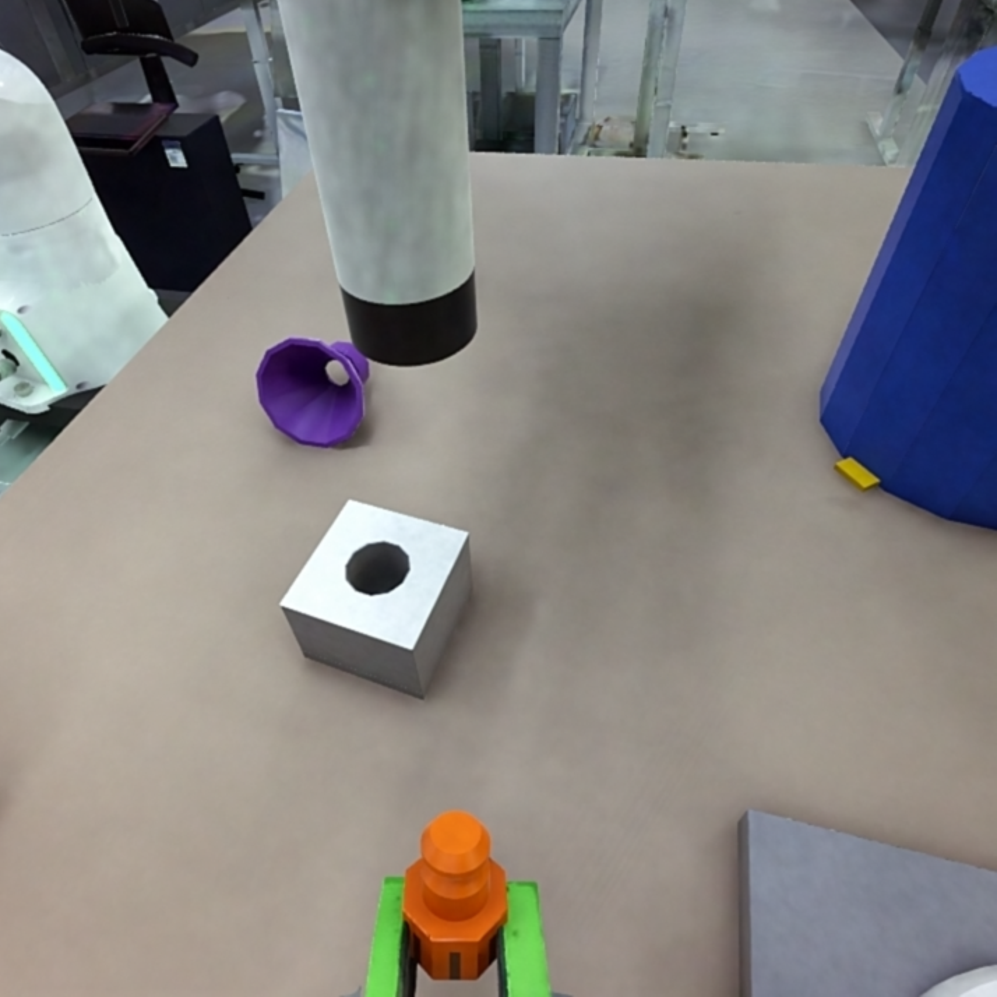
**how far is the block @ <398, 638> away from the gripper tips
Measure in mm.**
Roughly 103 millimetres.

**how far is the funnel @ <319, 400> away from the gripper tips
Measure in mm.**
Roughly 283 millimetres.

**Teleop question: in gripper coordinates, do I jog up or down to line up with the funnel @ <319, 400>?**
Up.

